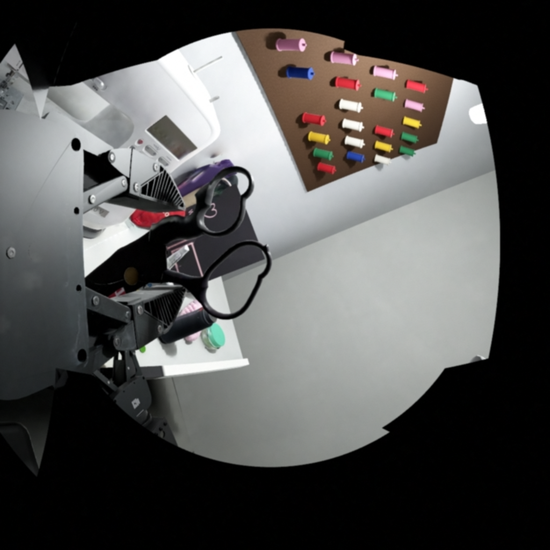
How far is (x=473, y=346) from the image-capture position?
1.115m

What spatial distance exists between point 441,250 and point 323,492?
5.169ft

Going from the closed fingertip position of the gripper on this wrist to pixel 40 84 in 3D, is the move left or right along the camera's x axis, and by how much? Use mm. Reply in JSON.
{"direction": "right", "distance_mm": 63}

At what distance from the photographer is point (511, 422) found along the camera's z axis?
0.038 feet

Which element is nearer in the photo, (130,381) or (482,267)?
(130,381)

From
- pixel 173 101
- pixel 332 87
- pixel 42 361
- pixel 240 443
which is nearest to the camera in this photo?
pixel 42 361

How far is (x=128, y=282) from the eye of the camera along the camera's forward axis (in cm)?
17.9

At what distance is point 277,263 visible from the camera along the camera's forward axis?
157.1cm

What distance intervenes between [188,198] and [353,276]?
97.6cm

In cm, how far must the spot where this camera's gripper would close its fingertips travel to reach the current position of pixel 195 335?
45.0

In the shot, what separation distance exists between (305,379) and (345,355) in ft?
0.798

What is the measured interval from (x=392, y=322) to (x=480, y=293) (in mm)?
535

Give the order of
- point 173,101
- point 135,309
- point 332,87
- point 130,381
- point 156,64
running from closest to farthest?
point 135,309
point 156,64
point 173,101
point 130,381
point 332,87

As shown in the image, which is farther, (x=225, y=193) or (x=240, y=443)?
(x=240, y=443)

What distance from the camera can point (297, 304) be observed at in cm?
147.4

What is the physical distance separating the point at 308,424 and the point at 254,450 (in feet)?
1.187

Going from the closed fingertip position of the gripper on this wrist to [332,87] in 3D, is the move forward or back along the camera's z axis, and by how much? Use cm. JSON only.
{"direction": "forward", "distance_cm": 38.1}

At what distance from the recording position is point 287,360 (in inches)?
55.54

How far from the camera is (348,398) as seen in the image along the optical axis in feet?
4.132

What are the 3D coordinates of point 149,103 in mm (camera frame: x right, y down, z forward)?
(-158, -216, 272)

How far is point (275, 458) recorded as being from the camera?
4.188 ft

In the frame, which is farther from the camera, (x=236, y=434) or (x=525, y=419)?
(x=236, y=434)

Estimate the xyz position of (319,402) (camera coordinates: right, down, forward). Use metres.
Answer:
(0.233, 0.659, 1.299)

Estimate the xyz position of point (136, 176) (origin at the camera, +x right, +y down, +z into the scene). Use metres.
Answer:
(-0.071, -0.050, 0.121)

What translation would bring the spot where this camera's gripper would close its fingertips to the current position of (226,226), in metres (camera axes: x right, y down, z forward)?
(-0.044, -0.100, 0.464)

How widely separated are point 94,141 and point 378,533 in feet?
0.456

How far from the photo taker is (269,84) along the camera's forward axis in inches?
20.71
